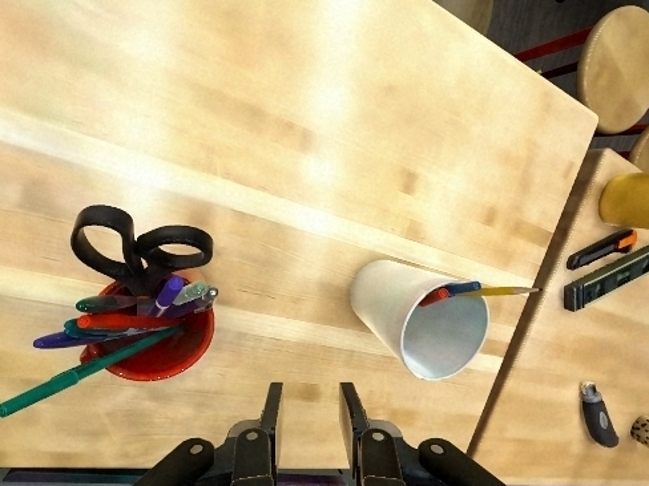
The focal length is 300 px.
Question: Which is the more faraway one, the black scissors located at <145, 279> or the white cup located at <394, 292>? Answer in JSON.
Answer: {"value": "white cup"}

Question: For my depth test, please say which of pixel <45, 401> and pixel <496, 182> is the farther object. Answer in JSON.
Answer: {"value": "pixel <496, 182>"}

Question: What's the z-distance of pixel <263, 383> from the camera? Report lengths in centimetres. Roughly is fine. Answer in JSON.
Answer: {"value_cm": 35}

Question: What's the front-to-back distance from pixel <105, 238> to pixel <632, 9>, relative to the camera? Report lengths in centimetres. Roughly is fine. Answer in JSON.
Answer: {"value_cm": 64}

